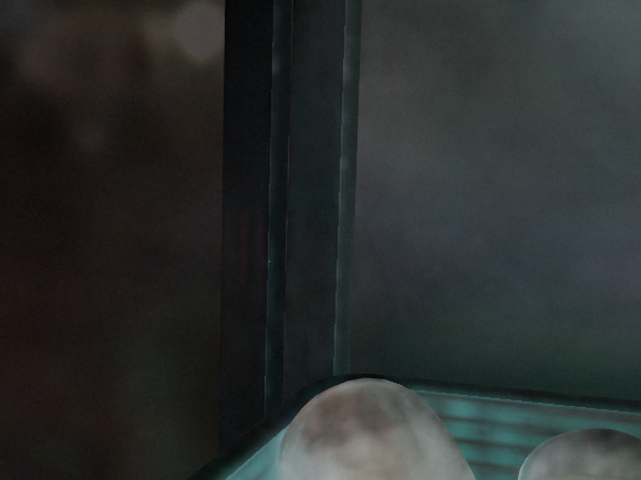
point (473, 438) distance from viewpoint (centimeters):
43
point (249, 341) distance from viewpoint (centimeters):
53
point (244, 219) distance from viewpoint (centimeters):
52
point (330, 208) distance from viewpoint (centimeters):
50
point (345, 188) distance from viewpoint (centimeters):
50
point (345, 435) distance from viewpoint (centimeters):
32
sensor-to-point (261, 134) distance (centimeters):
51
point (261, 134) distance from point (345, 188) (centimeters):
7
